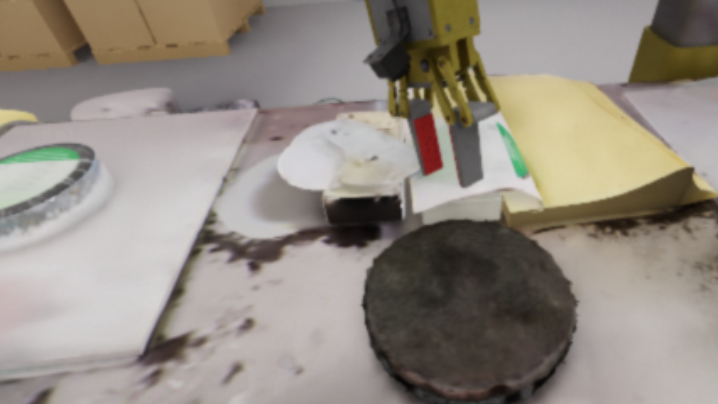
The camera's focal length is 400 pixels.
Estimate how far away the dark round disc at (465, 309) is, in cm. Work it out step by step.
Physical span: about 19.8 cm
Edges: (368, 332), (570, 286)
Apparent span = sqrt((570 - 368)^2 + (332 - 286)^2) = 207 px
Distance = focal length * physical span / apparent span = 400 * 19.8 / 207 = 38.3 cm
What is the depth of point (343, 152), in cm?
54.3
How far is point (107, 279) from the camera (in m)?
0.47
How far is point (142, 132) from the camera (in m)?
0.74
